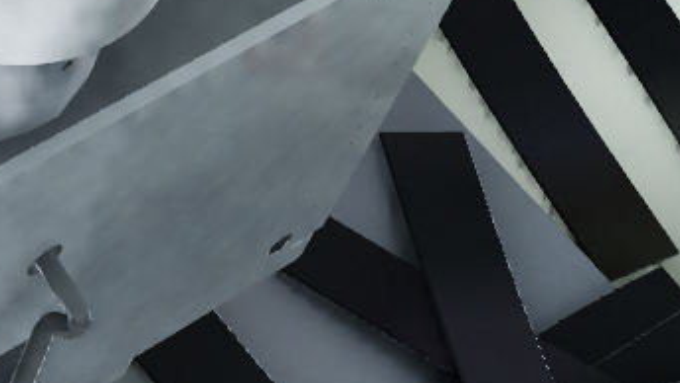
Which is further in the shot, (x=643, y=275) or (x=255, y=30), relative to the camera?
(x=643, y=275)

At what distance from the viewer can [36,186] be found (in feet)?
1.281

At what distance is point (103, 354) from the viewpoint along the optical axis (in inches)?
18.19

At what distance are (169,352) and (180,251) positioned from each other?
0.479 feet

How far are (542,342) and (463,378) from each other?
0.065 ft

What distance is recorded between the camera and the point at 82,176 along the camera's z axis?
1.307ft

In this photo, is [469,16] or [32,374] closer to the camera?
[32,374]

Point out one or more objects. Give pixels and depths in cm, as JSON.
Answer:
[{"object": "black strap", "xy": [512, 372], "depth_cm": 60.3}]

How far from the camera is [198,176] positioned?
429mm

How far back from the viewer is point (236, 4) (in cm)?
40.6

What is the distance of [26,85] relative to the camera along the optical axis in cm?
37.6

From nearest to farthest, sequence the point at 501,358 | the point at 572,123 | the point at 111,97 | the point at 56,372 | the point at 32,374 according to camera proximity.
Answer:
the point at 111,97 → the point at 32,374 → the point at 56,372 → the point at 501,358 → the point at 572,123

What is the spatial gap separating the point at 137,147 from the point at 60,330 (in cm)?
2.6

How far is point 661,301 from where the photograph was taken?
62.9cm

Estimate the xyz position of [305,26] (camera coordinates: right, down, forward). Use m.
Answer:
(-0.004, -0.020, 0.411)

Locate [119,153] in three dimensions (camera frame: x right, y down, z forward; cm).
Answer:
(-2.6, -0.5, 40.1)

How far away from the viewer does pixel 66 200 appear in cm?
40.1

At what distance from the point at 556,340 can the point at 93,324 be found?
0.184 meters
